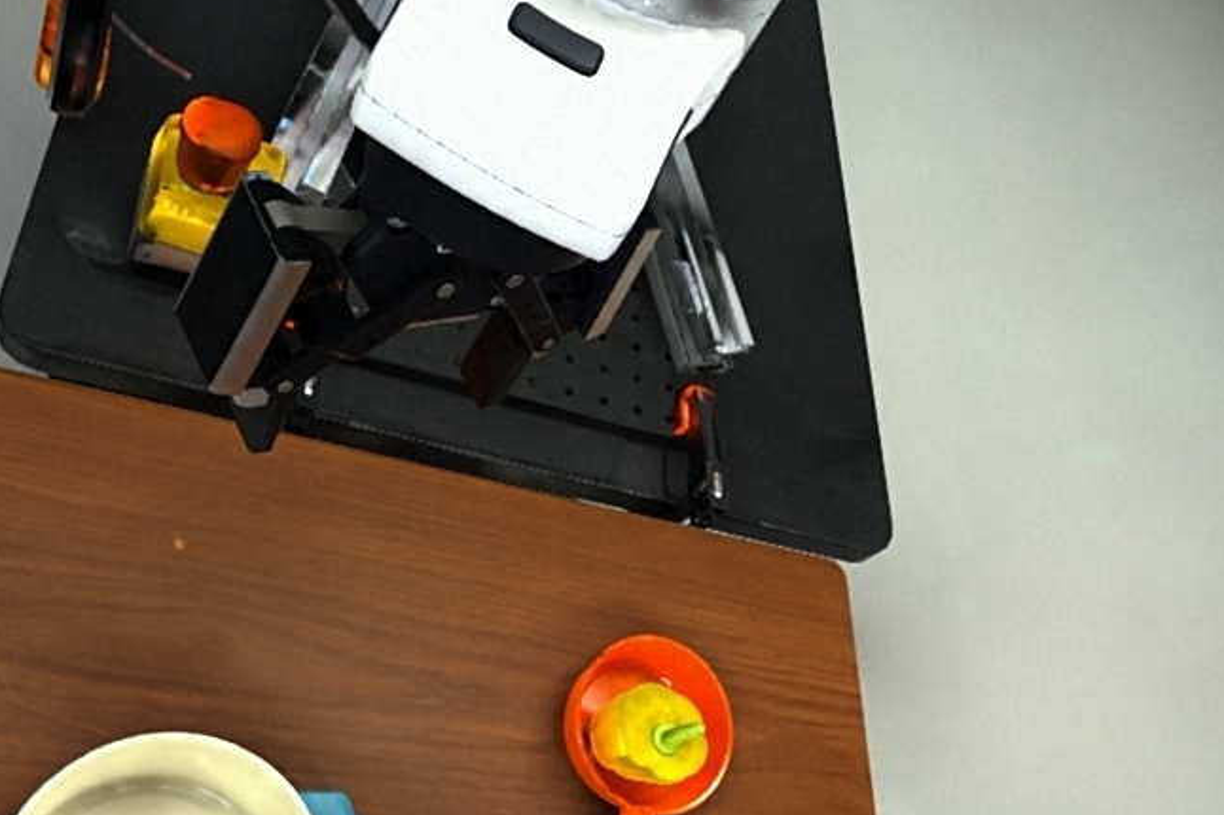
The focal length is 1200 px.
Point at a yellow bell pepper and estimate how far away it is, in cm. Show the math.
Position in the image: (667, 753)
Edges: (601, 762), (698, 713)
Size in the image = sqrt((698 - 601)**2 + (762 - 713)**2) = 109 px
Physical size ~ 5.3 cm
Distance = focal length * physical size / size in the image = 1200 * 5.3 / 109 = 58.3 cm
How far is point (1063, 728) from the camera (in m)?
1.637
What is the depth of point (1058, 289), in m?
2.156
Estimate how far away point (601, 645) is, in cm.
64.1
